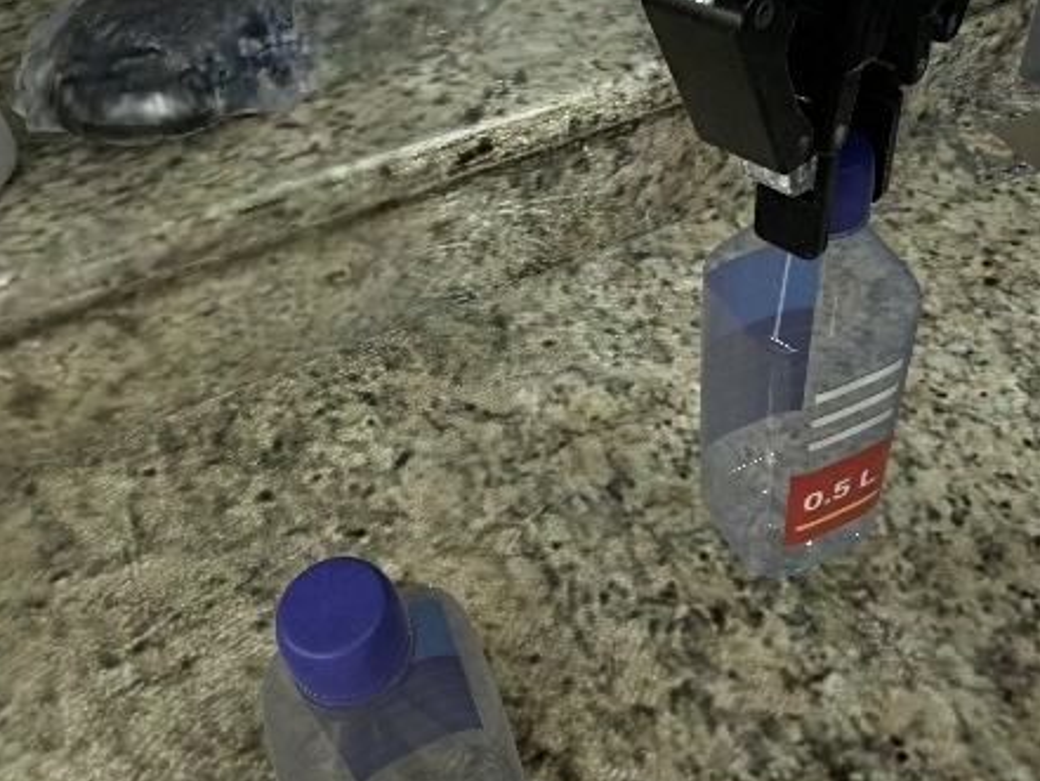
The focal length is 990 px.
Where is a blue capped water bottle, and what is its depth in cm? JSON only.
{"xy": [810, 477], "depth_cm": 34.1}
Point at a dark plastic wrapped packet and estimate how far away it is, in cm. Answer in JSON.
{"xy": [145, 53], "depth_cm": 49.5}
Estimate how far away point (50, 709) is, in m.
0.41
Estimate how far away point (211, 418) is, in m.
0.52
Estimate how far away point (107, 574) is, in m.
0.45
